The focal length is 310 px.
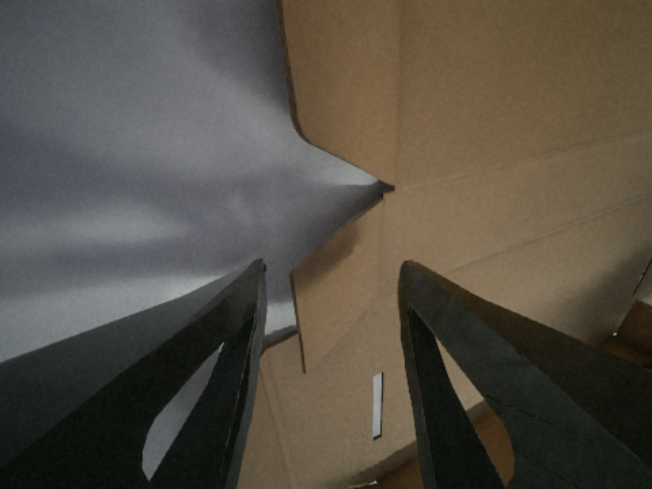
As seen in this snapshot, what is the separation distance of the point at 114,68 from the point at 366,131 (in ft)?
0.20

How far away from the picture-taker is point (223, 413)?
70 millimetres

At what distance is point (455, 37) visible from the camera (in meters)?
0.09

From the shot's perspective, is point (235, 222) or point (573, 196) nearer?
point (235, 222)

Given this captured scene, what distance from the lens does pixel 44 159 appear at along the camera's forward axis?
72 mm

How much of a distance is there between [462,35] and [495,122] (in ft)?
0.11

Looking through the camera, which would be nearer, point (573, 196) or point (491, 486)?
point (491, 486)

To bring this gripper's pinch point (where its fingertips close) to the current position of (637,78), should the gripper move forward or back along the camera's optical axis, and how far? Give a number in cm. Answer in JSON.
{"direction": "forward", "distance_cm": 4.4}

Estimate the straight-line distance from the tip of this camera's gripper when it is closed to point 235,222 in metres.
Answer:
0.03

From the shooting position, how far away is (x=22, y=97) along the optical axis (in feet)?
0.22

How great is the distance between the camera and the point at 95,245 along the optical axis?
8.3 centimetres

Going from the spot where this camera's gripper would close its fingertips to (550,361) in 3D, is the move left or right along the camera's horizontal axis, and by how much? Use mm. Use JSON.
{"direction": "right", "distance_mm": 24}

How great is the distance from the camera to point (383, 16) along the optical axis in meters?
0.08

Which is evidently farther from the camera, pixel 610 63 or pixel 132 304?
pixel 610 63

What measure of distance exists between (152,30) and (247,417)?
0.296 ft

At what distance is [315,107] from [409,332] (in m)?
0.06

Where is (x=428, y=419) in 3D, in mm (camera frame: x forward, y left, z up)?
(67, -23, -38)

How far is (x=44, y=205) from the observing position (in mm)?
75

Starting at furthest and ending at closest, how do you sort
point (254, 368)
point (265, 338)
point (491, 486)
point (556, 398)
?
point (265, 338)
point (254, 368)
point (491, 486)
point (556, 398)

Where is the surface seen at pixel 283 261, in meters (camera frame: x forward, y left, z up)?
(0.108, 0.014, -0.006)

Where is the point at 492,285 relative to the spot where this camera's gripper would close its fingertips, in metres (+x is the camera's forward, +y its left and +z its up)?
(0.073, -0.089, -0.013)

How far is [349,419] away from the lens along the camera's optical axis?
0.16 m

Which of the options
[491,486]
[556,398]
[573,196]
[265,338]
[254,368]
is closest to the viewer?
[556,398]

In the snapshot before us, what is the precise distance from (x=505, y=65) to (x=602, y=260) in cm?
18.6

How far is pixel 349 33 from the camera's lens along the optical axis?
0.07m

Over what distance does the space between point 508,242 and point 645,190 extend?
0.13m

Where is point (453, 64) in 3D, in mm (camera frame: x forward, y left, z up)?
(97, -40, 57)
